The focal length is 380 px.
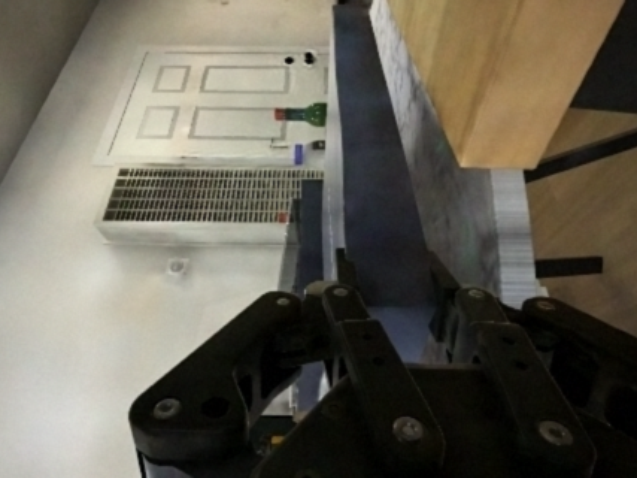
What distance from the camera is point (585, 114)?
1.23 metres

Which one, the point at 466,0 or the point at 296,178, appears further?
the point at 296,178

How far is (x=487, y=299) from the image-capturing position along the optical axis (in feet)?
0.39

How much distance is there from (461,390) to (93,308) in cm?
200.2

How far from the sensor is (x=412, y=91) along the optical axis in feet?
1.32

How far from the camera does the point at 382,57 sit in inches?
22.51

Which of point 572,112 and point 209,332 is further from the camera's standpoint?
point 209,332

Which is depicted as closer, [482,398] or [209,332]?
[482,398]

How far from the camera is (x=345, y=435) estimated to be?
7.5 centimetres

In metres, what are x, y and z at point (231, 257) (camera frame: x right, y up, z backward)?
(-0.435, -0.094, -1.907)

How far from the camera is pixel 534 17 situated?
103 mm

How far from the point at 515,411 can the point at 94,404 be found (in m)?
1.87

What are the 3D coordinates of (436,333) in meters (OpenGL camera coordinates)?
(0.042, -0.034, -0.138)

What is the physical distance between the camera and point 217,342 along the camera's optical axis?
97 mm

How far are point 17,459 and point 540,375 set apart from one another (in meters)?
1.99

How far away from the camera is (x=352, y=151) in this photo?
19.7 cm

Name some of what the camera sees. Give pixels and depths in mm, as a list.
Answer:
- green sauce bottle [317, 118]: 776 mm
- blue box lid [369, 148]: 198 mm

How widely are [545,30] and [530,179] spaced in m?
0.67
